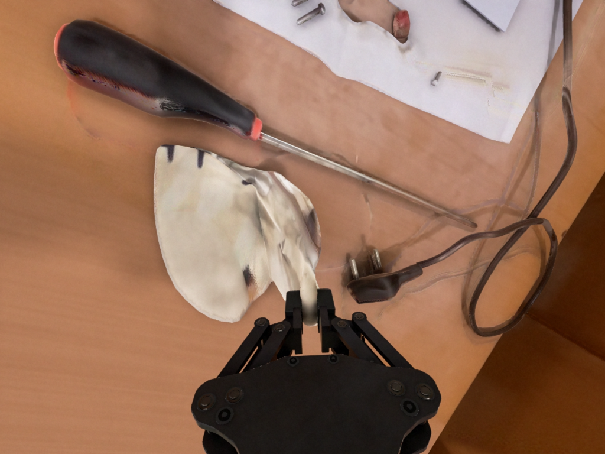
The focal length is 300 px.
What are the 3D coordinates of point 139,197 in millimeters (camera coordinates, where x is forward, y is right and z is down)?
(214, -119, -21)

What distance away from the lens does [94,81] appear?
0.163 metres

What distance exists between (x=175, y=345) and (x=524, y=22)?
409 mm

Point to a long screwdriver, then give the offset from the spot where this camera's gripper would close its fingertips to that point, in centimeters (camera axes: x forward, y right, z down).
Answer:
[111, 65], offset (-1.7, -10.6, -12.7)

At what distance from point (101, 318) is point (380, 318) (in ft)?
0.830

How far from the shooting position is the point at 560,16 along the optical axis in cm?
26.0

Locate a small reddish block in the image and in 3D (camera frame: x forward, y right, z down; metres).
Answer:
[400, 16], at (0.218, 0.073, -0.155)

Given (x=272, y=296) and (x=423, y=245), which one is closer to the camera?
(x=272, y=296)

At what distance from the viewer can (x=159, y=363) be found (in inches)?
10.13

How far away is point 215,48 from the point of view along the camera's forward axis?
200 millimetres

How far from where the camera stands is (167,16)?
18.8cm

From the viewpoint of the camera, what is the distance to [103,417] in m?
0.258

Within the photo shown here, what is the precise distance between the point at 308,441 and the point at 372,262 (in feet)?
0.641

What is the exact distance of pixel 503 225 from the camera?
12.47 inches

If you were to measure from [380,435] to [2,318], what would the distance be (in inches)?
10.62

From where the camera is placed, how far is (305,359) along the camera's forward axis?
121 millimetres

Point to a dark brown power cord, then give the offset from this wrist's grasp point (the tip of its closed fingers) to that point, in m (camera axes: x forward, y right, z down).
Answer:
[361,290], offset (0.076, 0.047, 0.014)

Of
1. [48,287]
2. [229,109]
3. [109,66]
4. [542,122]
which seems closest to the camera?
[109,66]

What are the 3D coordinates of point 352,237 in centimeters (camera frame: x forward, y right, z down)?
(27.2, 4.6, 1.0)

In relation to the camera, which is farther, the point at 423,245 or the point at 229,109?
the point at 423,245
